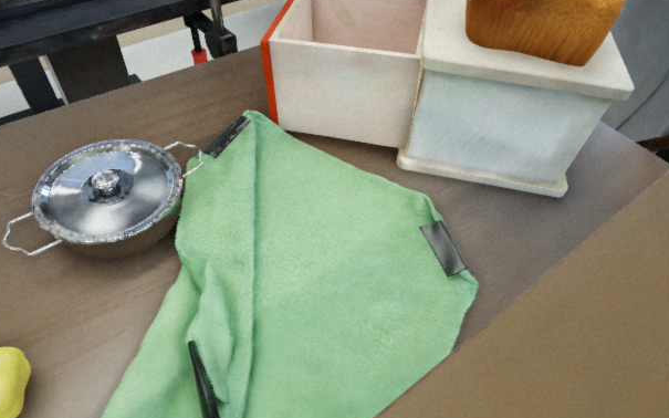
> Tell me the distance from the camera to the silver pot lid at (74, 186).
Around 32.6 centimeters
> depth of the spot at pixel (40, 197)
Around 31.7 centimeters
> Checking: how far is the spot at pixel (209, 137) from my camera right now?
Around 41.5 centimeters
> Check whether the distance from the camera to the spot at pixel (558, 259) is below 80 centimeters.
Yes
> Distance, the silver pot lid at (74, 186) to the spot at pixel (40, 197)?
Around 2.2 centimeters
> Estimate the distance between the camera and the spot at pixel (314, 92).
Around 38.8 centimeters
